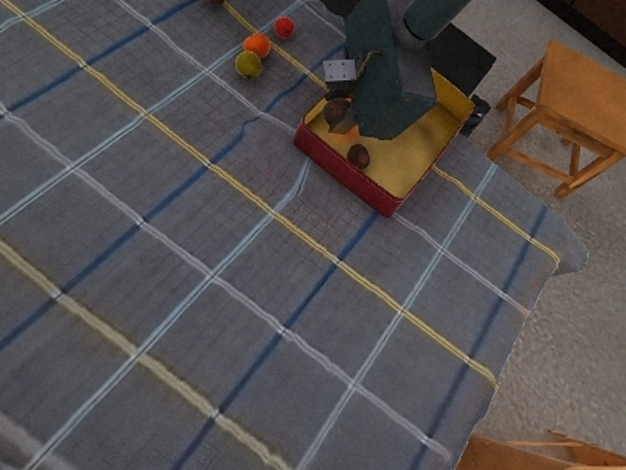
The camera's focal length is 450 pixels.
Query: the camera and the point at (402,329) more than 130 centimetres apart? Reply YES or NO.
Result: NO
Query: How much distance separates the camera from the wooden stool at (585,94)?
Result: 123.6 centimetres
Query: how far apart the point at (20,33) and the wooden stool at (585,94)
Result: 135.9 centimetres
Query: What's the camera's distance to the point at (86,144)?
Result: 56.8 centimetres
